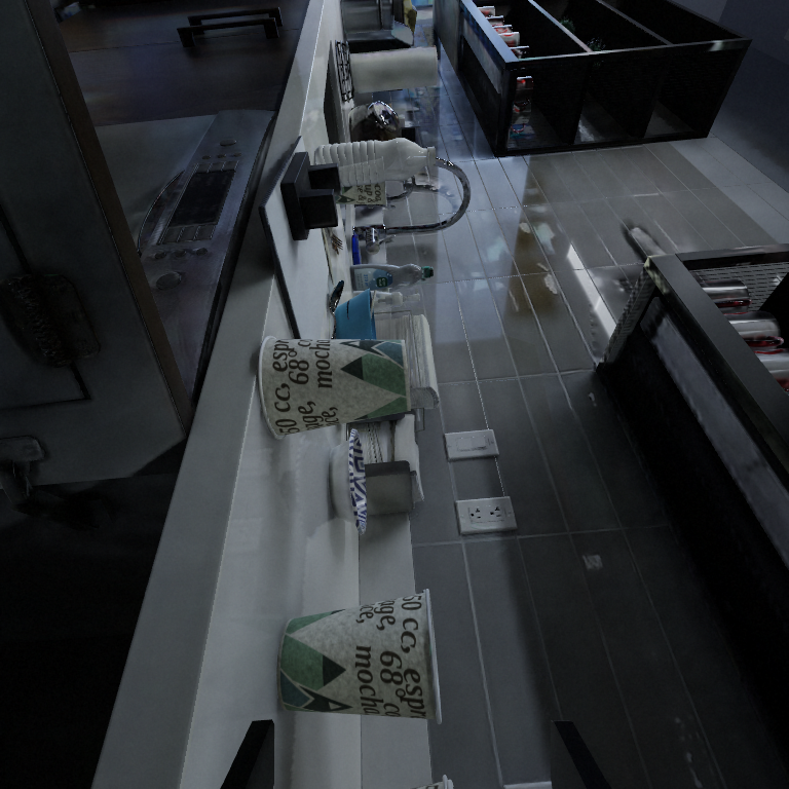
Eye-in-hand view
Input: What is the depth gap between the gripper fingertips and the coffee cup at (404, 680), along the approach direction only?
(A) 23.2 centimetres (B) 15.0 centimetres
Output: (B)
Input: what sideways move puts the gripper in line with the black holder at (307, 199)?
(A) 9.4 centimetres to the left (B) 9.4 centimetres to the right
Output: (A)
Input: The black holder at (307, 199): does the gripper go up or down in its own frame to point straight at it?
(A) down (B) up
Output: (B)
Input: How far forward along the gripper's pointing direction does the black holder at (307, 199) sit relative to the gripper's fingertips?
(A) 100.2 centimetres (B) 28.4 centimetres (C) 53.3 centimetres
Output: (B)
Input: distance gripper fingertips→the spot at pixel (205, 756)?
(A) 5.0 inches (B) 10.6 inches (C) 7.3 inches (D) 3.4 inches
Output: (A)
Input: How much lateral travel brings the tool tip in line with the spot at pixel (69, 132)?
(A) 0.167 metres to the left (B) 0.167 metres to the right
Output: (A)
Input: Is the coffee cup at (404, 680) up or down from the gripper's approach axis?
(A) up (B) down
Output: (B)
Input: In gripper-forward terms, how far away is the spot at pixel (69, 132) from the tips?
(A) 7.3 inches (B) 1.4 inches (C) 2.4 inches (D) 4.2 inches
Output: (C)
